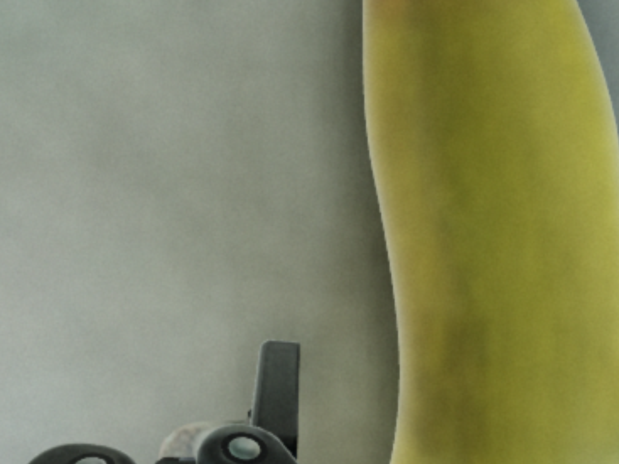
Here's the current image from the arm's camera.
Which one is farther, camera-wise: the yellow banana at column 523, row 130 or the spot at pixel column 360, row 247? Looks like the spot at pixel column 360, row 247.
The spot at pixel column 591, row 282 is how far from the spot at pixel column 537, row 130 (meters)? ~0.024 metres
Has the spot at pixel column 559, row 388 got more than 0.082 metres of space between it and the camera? Yes
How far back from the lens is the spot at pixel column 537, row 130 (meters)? Approximately 0.128 metres.
